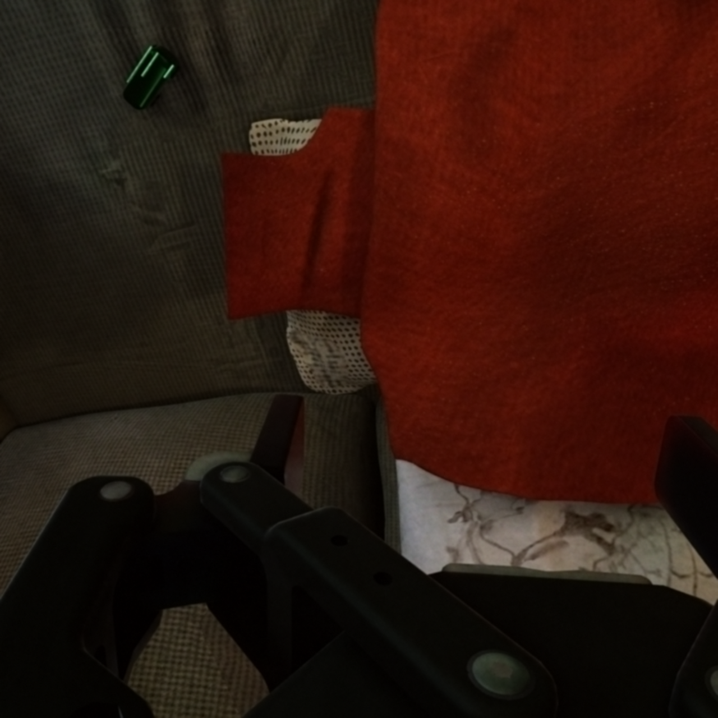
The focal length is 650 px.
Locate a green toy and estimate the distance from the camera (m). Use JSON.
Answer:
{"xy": [159, 66], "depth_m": 0.567}

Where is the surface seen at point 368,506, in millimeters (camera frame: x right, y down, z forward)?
(10, 159, 697)

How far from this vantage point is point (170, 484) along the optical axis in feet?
2.161

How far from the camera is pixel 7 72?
0.616 m

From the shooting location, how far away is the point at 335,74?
0.591m

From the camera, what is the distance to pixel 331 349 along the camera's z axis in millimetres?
608

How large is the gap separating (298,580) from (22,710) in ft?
0.110

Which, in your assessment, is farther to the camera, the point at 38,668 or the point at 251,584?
the point at 251,584

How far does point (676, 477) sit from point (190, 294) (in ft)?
2.111

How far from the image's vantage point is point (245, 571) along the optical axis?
113mm

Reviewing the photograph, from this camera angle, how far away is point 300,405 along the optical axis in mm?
148

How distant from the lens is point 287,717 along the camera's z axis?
0.069m

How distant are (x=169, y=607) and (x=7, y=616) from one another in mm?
36

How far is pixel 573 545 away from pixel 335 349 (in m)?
0.266

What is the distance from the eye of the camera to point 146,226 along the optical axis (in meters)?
0.686

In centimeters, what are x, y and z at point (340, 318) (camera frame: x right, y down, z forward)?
(-1.6, -3.6, 57.1)

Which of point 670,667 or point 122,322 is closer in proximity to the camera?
point 670,667

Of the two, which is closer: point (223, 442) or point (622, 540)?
point (622, 540)
